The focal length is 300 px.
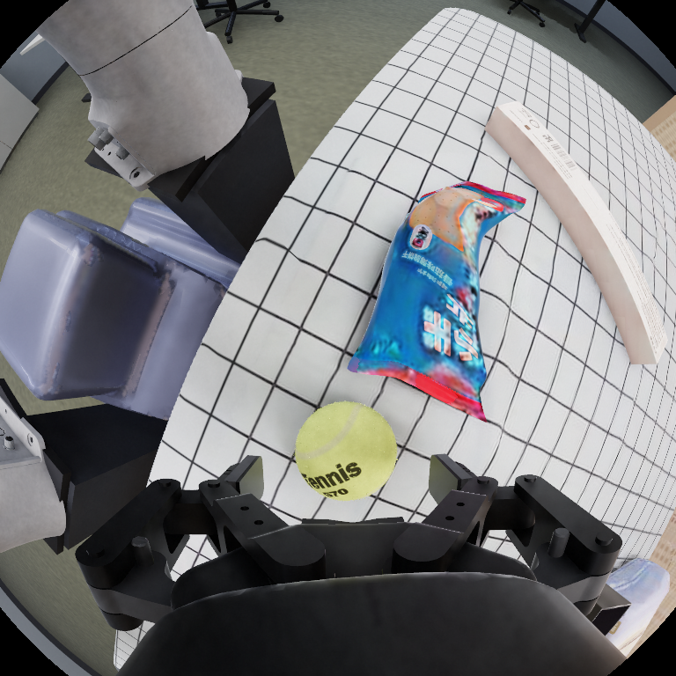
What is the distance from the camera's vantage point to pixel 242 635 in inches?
0.63

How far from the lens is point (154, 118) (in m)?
0.168

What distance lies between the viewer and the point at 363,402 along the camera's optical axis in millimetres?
225

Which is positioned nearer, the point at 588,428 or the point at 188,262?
the point at 588,428

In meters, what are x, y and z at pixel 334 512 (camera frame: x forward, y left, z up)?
(0.218, 0.003, -0.145)

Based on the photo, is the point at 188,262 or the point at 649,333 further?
the point at 188,262

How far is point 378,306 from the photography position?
19.9 centimetres

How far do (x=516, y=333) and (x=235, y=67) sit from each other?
1.826 metres

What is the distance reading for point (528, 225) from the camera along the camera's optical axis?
9.24 inches

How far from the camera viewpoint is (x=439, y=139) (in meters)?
0.243

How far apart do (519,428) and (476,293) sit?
0.440 ft

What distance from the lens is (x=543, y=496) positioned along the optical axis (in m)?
0.073

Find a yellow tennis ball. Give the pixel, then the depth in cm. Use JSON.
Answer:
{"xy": [355, 436], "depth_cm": 16.2}

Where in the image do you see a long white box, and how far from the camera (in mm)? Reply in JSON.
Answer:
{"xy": [524, 135], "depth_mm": 202}

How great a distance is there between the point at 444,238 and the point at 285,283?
0.126 meters

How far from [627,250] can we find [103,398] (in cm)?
69.4

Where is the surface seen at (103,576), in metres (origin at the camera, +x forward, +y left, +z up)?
(0.036, 0.053, -0.054)

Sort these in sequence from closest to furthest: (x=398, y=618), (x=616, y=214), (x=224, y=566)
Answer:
(x=398, y=618)
(x=224, y=566)
(x=616, y=214)

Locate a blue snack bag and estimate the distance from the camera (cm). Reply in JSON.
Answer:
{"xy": [426, 284], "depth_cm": 17.9}

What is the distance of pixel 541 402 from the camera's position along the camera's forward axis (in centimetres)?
22.2
